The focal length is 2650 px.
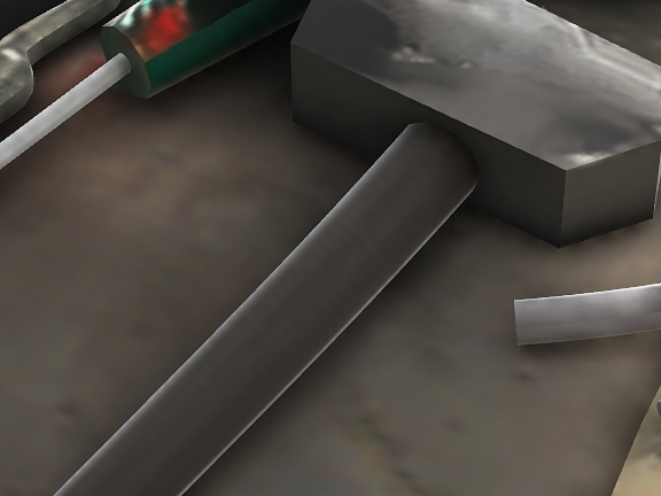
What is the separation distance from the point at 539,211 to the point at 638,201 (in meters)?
0.024

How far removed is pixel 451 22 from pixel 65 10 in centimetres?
10.3

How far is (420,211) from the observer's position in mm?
619

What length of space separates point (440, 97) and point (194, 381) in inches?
3.88

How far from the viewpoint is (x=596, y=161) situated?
0.617m

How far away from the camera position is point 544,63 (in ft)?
2.094

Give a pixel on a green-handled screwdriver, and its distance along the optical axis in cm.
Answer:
[130, 40], 65.3 cm

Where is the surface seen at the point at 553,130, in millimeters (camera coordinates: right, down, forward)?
(52, -28, 624)

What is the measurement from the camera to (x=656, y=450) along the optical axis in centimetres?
59.1

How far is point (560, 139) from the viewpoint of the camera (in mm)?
622

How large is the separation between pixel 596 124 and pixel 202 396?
0.118 m

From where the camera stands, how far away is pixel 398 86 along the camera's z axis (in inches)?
24.95

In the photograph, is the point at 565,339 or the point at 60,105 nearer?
the point at 565,339

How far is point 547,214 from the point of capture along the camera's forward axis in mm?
630

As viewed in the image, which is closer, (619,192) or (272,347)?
(272,347)

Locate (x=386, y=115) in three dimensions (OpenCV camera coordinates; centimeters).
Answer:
(1.3, -3.2, 64.1)

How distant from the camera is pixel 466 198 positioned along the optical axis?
64.4 centimetres
